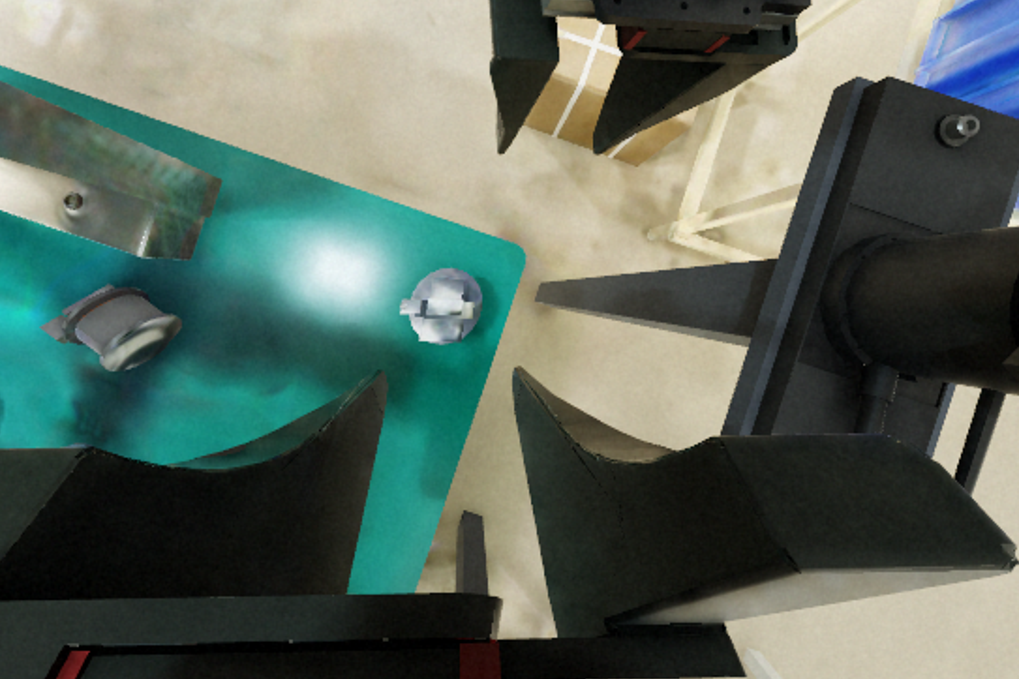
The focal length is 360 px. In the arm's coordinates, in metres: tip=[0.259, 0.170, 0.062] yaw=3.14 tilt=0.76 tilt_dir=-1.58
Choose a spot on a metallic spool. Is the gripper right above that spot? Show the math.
Metallic spool: pixel (443, 299)
Going straight down, the gripper lands at: (451, 347)
Error right in the picture ≈ -0.002 m
Error up in the picture ≈ 0.026 m
Picture right, in the arm's axes = (cos(yaw), sin(yaw)) = (cos(3.14), sin(3.14)) = (-1.000, 0.002)
Picture up, in the arm's axes = (-sin(yaw), cos(yaw)) = (-0.002, -1.000)
Move = error right * picture right + error up * picture up = -0.002 * (-1.000, 0.002) + 0.026 * (-0.002, -1.000) = (0.002, -0.026) m
New position = tip + move = (0.259, 0.170) + (0.002, -0.026) = (0.261, 0.144) m
Distance to move = sqrt(0.002^2 + (-0.026)^2) = 0.026 m
Lined up (within 0.02 m)? 0.026 >= 0.02, so no
